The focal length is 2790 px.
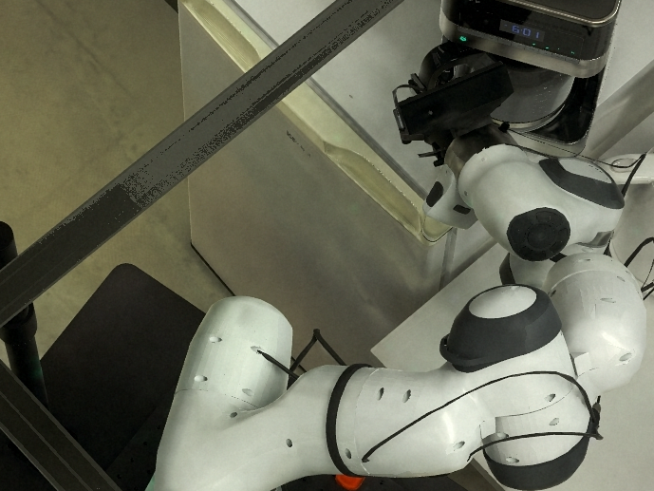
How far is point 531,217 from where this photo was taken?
10.071ft

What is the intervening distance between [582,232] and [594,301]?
0.258 metres

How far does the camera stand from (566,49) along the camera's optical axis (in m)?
3.197

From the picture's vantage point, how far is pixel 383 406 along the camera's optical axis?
2794mm

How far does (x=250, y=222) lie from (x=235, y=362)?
1.035 m

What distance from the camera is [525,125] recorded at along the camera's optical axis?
3.384m

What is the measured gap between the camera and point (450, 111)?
3166 millimetres

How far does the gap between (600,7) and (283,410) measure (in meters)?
0.628

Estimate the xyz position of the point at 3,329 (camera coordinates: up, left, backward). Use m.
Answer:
(-0.087, 0.338, -2.917)

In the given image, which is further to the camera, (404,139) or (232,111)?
(404,139)

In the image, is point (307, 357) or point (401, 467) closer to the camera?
point (401, 467)

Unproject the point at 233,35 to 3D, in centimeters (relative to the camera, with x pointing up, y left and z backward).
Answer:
(26.5, 11.8, -353.8)

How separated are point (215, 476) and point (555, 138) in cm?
76.7

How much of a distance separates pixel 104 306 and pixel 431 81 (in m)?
0.485

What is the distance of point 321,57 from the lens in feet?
4.992

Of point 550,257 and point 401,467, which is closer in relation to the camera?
point 401,467

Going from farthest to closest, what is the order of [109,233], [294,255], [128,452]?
[294,255] → [128,452] → [109,233]

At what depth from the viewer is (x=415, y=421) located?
2732 millimetres

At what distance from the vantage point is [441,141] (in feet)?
10.575

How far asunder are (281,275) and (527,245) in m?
0.945

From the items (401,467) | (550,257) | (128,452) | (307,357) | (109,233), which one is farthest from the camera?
(307,357)

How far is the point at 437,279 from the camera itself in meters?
3.570

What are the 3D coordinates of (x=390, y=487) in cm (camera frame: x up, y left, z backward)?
(-28.6, -7.5, -330.2)
